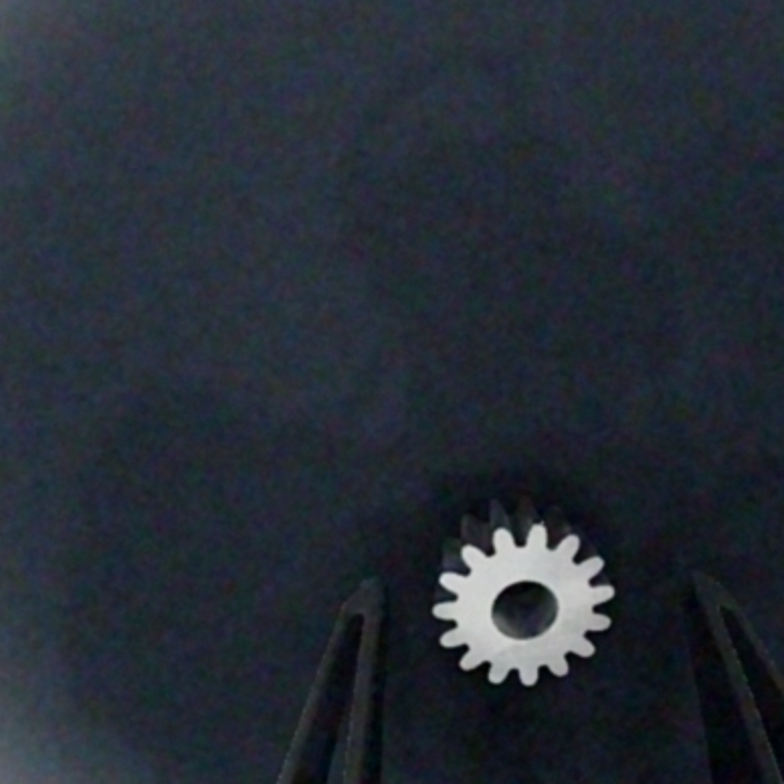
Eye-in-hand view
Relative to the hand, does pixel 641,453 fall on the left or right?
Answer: right
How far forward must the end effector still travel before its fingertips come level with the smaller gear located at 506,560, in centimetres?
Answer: around 0.8 centimetres
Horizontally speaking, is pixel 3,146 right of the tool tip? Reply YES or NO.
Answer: NO
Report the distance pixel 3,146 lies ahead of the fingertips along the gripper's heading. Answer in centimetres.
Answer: around 9.8 centimetres
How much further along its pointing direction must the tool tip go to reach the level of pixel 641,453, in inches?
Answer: around 1.6 inches
